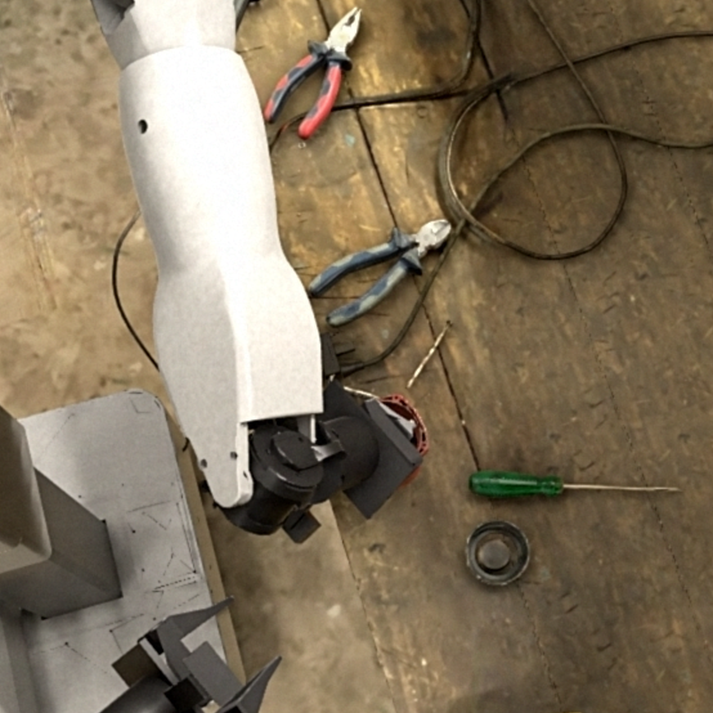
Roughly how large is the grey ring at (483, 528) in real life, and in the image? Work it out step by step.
Physical span ≈ 6.5 cm
Opposite edges: (497, 519), (497, 585)
Apparent span = 585 - 519 = 66 px
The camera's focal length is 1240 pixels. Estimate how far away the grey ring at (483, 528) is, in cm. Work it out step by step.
Distance from the camera = focal length · physical span / apparent span = 1240 · 6.5 / 66 = 122.1 cm
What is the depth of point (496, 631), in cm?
119.0
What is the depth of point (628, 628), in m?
1.19
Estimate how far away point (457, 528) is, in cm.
121.5
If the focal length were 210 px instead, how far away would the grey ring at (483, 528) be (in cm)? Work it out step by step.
Distance from the camera = focal length · physical span / apparent span = 210 · 6.5 / 66 = 20.7 cm
